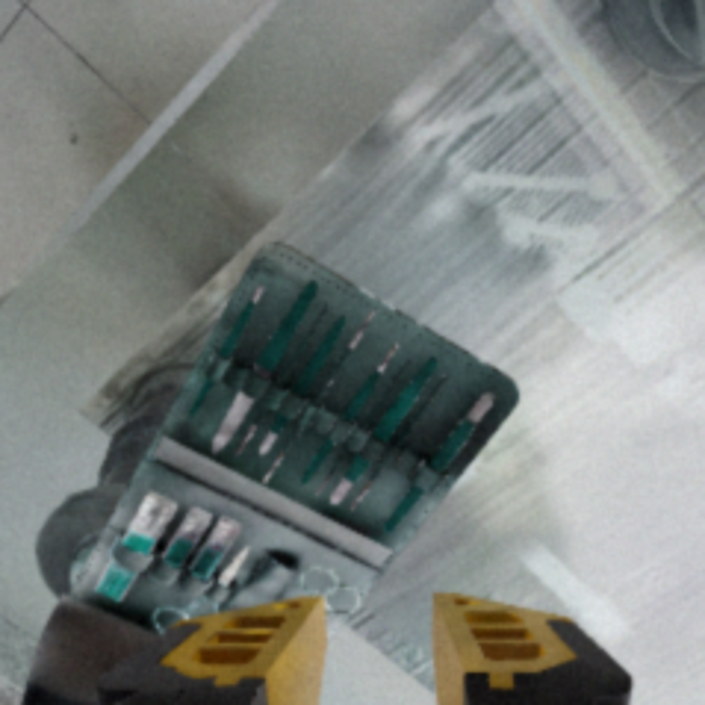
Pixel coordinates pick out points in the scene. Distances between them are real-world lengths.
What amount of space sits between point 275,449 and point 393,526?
0.069 meters

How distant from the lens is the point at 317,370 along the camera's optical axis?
345mm

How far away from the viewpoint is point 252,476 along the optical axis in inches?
14.69

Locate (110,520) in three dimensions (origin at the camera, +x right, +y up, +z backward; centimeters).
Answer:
(-11.9, -8.4, -39.0)

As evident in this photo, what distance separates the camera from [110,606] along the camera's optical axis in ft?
1.356

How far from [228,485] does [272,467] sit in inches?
1.05

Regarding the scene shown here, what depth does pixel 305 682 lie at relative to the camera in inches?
5.92

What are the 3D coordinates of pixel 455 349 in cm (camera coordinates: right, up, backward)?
(4.5, 0.0, -33.9)

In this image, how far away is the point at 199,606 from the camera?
0.409 meters

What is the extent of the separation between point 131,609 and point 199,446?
0.112m

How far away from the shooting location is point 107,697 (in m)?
0.112

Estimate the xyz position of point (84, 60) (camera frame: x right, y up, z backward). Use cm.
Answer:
(-23.2, 25.1, -72.3)

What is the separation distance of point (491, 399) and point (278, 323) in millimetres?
99

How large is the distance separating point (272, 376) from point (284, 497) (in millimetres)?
66

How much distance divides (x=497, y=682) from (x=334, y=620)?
31.3 cm

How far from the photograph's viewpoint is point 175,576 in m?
0.393

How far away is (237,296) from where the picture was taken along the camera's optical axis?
1.103 feet

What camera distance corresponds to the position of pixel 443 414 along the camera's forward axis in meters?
0.352
